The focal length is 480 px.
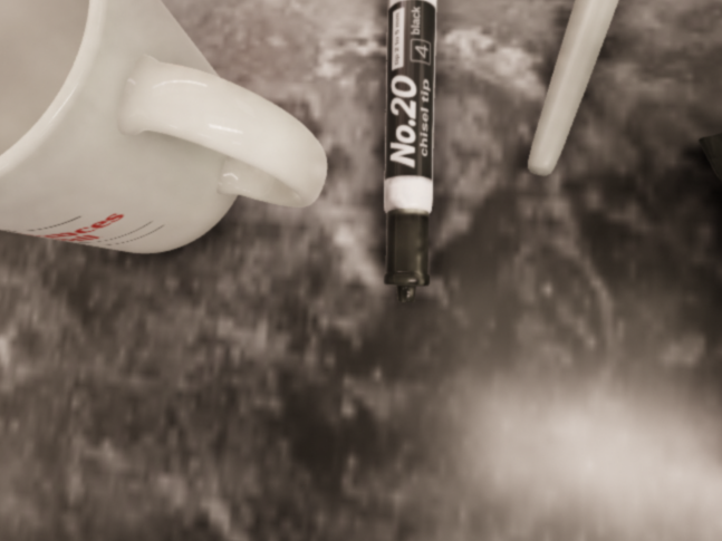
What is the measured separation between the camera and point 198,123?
3.86 inches

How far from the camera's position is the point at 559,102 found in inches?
6.47

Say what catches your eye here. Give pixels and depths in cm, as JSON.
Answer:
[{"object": "thick whiteboard marker", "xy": [407, 180], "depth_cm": 16.2}, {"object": "slim stick", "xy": [571, 59], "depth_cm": 16.5}]

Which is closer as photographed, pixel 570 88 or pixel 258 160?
pixel 258 160

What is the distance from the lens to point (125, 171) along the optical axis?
4.55 inches

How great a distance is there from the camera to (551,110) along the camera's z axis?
0.542 ft

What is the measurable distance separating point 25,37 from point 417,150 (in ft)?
0.44

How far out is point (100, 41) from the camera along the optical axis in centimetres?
9.0

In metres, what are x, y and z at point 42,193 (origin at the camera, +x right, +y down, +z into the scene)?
(-0.069, -0.017, 0.102)

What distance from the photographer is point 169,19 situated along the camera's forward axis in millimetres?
123

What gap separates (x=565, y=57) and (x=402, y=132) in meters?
0.06

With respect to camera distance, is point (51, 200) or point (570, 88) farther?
point (570, 88)

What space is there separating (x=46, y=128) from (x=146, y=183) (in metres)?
0.04

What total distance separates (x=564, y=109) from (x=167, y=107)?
0.13 metres

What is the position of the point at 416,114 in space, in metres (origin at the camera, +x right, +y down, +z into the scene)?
(0.019, -0.054, 0.163)

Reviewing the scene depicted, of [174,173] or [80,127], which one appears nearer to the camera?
[80,127]

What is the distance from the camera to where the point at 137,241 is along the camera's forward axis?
0.16m

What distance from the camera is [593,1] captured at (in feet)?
0.54
